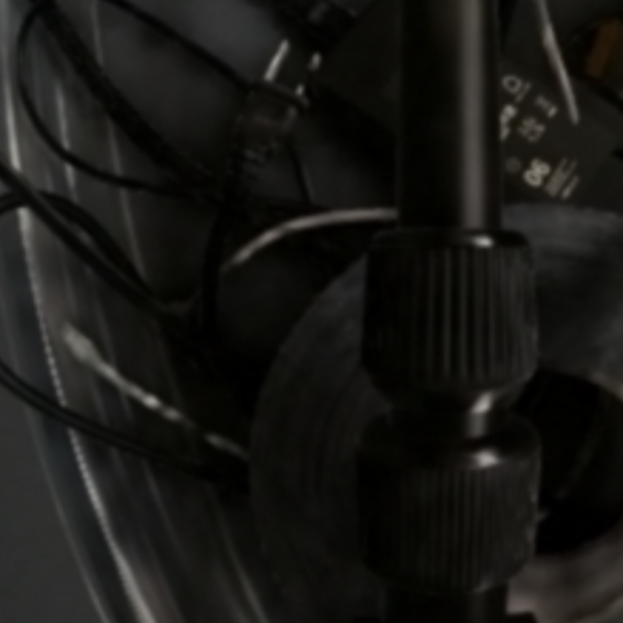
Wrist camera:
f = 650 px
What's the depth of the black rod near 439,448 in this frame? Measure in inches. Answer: 4 in.
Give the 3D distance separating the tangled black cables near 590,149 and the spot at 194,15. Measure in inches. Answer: 6 in.
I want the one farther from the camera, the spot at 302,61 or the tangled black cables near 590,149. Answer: The spot at 302,61.
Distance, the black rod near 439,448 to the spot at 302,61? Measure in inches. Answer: 7 in.
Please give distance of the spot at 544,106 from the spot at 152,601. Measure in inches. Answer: 9 in.
